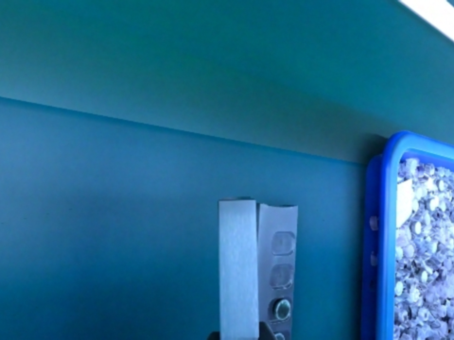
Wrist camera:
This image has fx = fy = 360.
### State the lateral offset of the blue plastic tray at x=377, y=204 with respect to the gripper tips. Answer in a sentence.
Seen from the wrist camera, the blue plastic tray at x=377, y=204 is offset from the fingertips by 110 mm to the right.

### How far does the blue plastic tray at x=377, y=204 lie from the point of view of this shot? Answer in a sentence.
From the lens, the blue plastic tray at x=377, y=204 is about 277 mm away.

